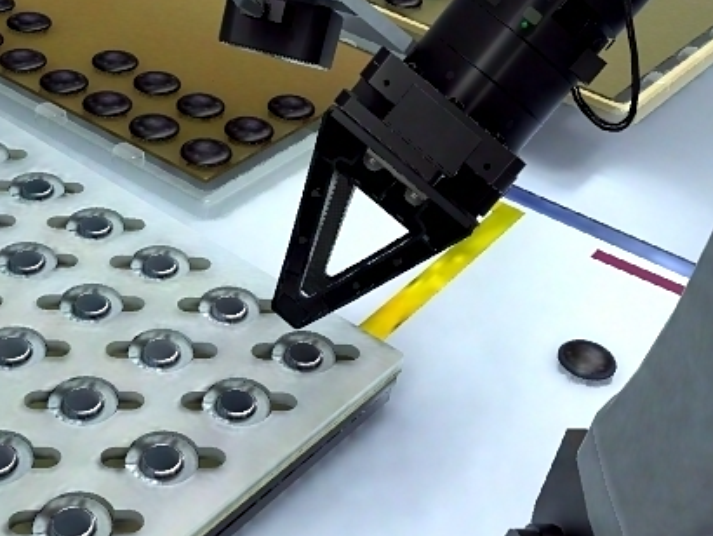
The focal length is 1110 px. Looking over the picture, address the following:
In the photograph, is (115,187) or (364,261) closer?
(364,261)

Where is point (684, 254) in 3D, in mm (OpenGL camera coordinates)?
(207, 8, -715)

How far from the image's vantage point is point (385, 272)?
0.414m

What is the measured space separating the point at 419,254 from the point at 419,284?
0.799 feet

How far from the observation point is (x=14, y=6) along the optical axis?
2.780 ft

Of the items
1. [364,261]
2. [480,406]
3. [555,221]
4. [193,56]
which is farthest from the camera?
[193,56]

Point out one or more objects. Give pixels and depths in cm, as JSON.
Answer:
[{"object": "white tray", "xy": [312, 406], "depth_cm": 51.4}, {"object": "cream-rimmed tray", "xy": [679, 65], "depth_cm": 92.2}, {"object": "clear plastic tray", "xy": [59, 126], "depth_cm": 72.2}]

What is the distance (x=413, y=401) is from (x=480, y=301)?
99 millimetres

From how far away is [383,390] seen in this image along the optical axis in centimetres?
55.1

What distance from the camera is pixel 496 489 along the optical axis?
20.90 inches

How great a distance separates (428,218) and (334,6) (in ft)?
0.327

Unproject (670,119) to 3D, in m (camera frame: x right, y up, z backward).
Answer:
(0.241, 0.115, -0.866)

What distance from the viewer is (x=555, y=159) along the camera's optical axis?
79.3 centimetres

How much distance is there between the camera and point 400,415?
0.563 metres

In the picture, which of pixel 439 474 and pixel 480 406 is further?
pixel 480 406

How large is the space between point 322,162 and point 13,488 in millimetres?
186

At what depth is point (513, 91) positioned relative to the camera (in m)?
0.403

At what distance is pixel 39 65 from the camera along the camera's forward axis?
772mm
